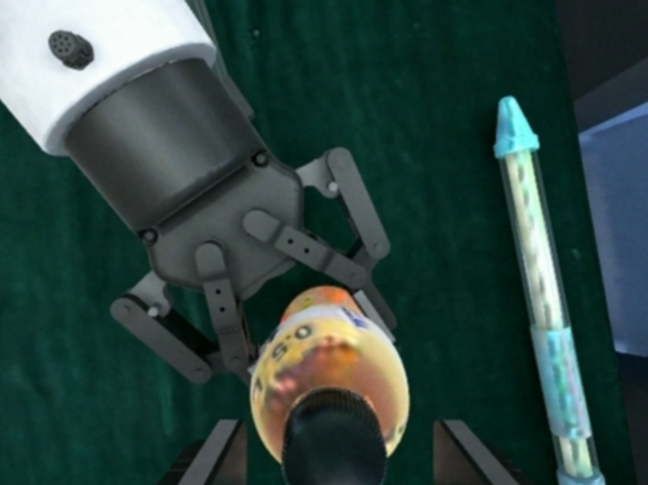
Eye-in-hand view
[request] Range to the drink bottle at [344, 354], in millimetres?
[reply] 137 mm
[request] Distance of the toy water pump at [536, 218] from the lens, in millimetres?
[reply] 286 mm
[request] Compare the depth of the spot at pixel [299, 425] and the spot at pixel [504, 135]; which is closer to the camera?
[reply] the spot at pixel [299, 425]
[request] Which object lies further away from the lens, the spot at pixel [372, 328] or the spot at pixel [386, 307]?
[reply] the spot at pixel [386, 307]
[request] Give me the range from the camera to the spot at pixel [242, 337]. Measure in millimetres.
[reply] 194 mm
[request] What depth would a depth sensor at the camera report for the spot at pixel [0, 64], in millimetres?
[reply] 136 mm
